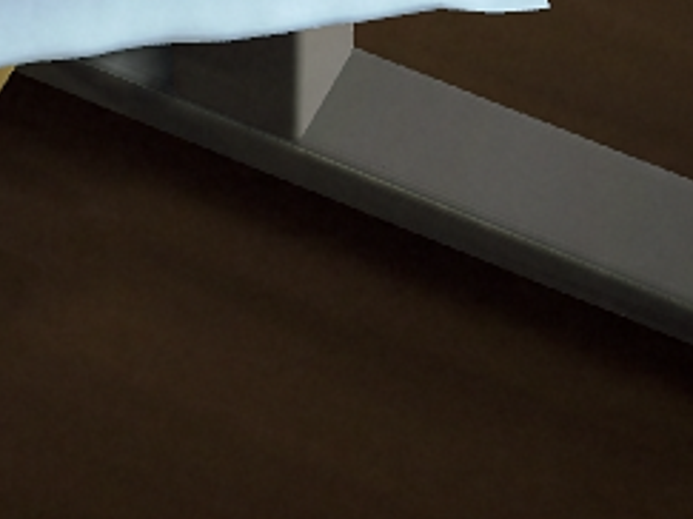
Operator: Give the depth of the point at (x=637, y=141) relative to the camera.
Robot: Approx. 142 centimetres
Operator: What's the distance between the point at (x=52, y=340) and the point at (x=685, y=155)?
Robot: Approx. 24 centimetres
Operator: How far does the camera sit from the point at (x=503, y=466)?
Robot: Approx. 134 centimetres
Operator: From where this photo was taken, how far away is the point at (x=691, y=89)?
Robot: Approx. 143 centimetres
